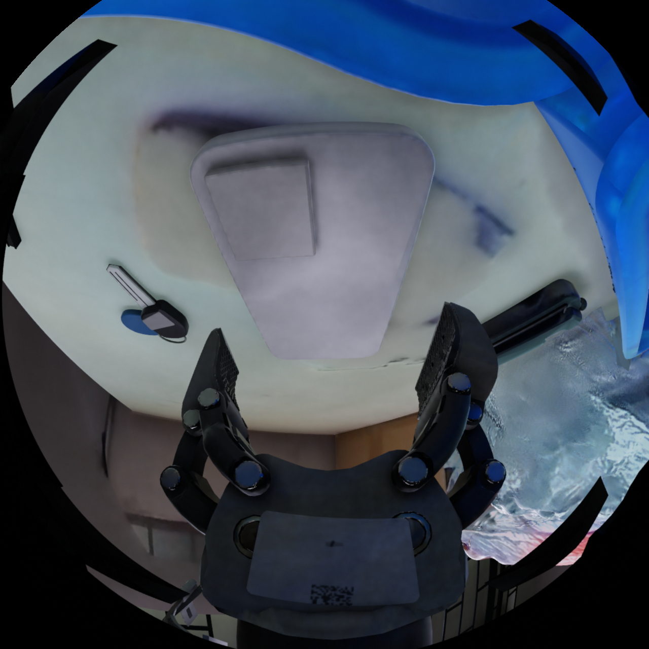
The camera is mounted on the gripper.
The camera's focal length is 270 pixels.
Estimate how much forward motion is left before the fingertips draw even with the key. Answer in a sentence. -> Only counting the approach direction, the key is forward of the fingertip plane by 14 mm.
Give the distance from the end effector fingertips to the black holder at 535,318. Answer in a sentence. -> Right now, the black holder is 144 mm from the gripper tips.
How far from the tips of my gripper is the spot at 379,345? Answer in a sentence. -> Measured from the fingertips, the spot at 379,345 is 66 mm away.
